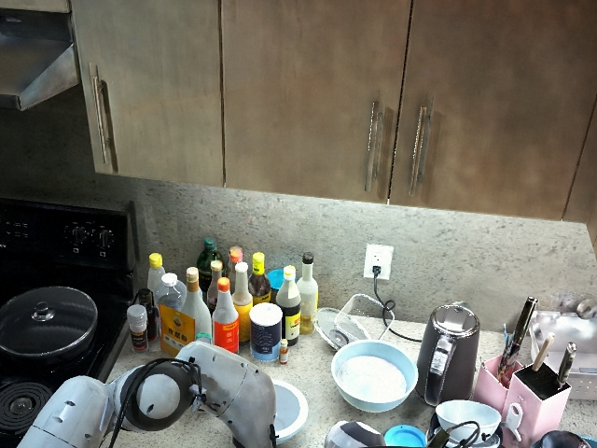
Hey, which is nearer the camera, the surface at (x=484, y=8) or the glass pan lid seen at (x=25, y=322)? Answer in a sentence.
Between the glass pan lid seen at (x=25, y=322) and the surface at (x=484, y=8), the nearer to the camera turns out to be the surface at (x=484, y=8).
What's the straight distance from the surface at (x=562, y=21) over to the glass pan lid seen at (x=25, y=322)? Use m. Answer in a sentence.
The distance from the surface at (x=562, y=21) to the glass pan lid seen at (x=25, y=322) is 1.45 meters.
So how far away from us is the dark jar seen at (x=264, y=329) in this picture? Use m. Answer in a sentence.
The distance from the camera to the dark jar seen at (x=264, y=329) is 2.01 meters.
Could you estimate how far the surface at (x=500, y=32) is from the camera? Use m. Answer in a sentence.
In this image, the depth of the surface at (x=500, y=32) is roughly 1.43 meters.
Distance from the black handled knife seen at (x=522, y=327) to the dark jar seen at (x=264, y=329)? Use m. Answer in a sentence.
From the dark jar seen at (x=264, y=329) to the black handled knife seen at (x=522, y=327) it is 0.65 meters.
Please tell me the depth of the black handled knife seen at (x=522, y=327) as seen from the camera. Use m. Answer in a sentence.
Measured from the camera, the black handled knife seen at (x=522, y=327) is 1.86 meters away.
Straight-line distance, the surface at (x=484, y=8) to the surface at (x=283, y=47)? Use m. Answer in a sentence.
The distance separating the surface at (x=484, y=8) and the surface at (x=283, y=47) is roughly 0.39 meters.
